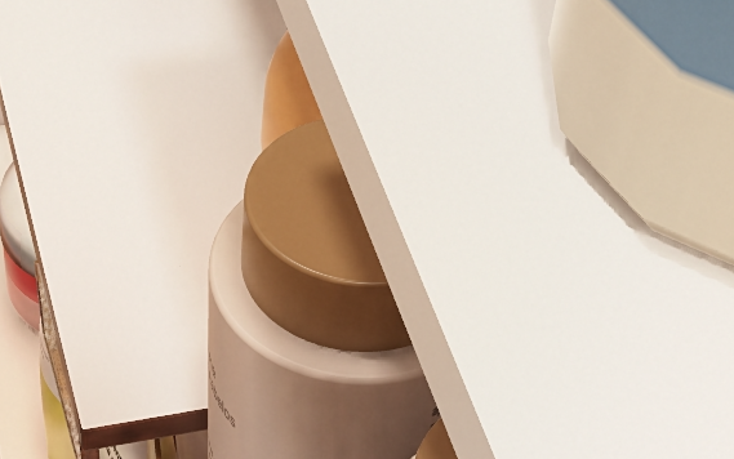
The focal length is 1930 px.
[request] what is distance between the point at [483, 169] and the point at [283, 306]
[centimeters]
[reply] About 16.7 centimeters.
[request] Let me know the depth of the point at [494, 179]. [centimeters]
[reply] The camera is 19.0 centimeters from the point at [494, 179].
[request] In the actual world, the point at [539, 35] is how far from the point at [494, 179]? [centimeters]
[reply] It comes to 2.3 centimeters.
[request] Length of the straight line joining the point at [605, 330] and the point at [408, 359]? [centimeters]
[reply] Around 18.0 centimeters, point to point.
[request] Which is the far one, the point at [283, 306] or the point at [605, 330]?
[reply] Probably the point at [283, 306].
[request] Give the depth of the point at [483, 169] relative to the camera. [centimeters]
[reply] 19.1 centimeters from the camera.
